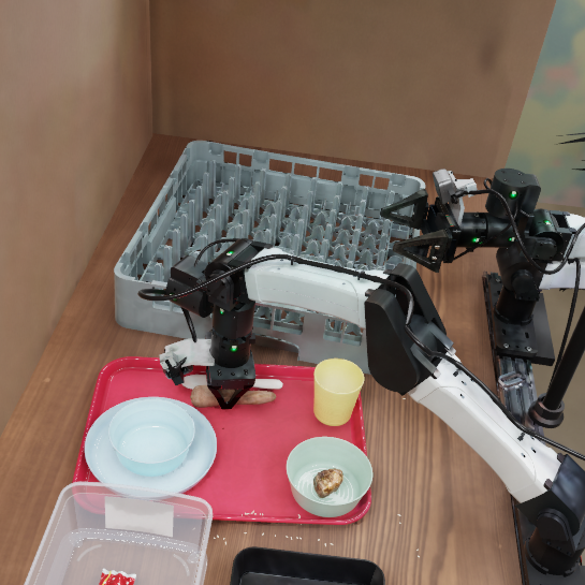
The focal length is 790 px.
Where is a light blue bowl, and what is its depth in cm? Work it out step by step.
Pixel: (136, 440)
Opposite edges: (117, 454), (191, 417)
Span in the image = √((191 − 117)² + (454 − 417)²) = 83 px
Actual span ≈ 12.1 cm
Depth = focal length × actual span / span in the image = 790 × 12.1 / 83 = 115.2 cm
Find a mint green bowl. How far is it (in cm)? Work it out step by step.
Pixel: (313, 458)
Opposite edges: (287, 477), (372, 477)
Span in the image = 372 − 287 = 85 px
Actual span ≈ 11.6 cm
Depth = focal length × actual span / span in the image = 790 × 11.6 / 85 = 107.8 cm
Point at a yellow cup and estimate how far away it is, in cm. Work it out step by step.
Pixel: (331, 410)
Opposite edges: (337, 425), (339, 358)
Span in the image = √((339 − 337)² + (425 − 358)²) = 67 px
Actual span ≈ 10.2 cm
Depth = focal length × actual span / span in the image = 790 × 10.2 / 67 = 120.3 cm
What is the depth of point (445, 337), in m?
0.961
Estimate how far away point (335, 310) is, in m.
0.961
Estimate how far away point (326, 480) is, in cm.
109.1
